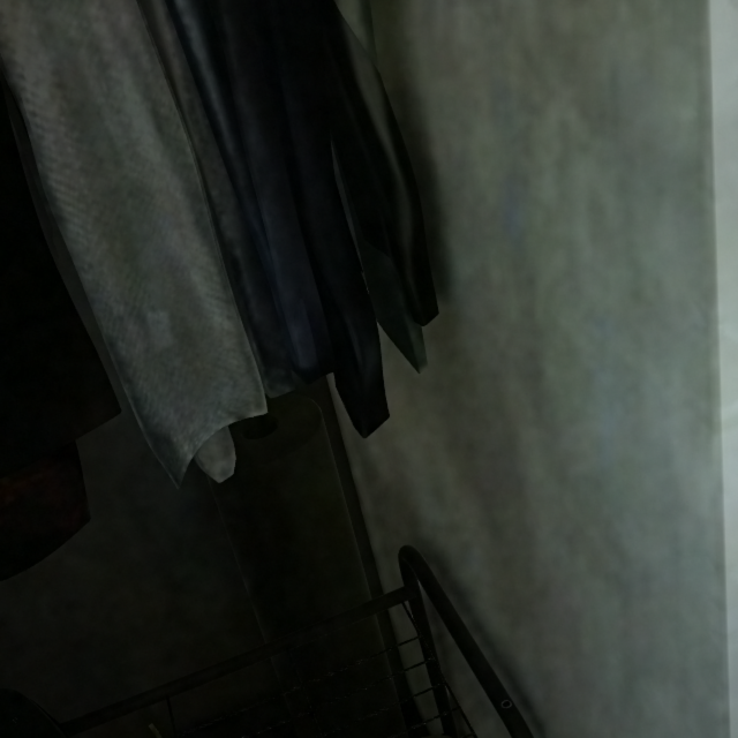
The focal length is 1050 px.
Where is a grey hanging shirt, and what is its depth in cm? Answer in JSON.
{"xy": [111, 195], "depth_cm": 50.3}
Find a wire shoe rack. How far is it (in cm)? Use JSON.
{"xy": [411, 592], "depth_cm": 93.0}
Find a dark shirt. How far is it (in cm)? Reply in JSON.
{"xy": [385, 225], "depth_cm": 52.1}
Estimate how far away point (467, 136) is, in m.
0.451
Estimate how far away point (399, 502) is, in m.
0.939
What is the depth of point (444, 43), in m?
0.440
